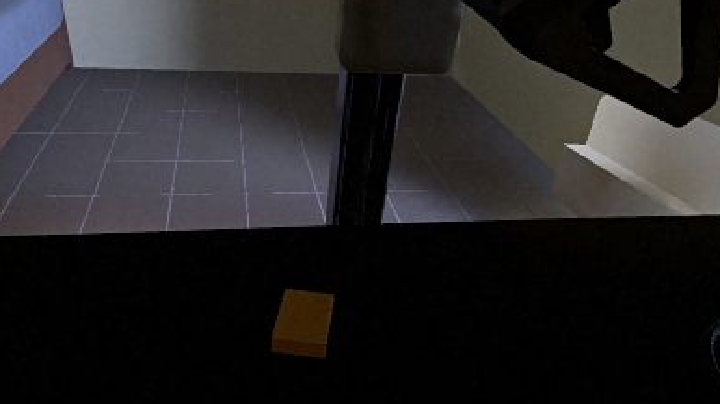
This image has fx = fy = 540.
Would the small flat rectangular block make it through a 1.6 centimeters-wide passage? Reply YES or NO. NO
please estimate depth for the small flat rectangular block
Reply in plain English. Roughly 35.2 centimeters.
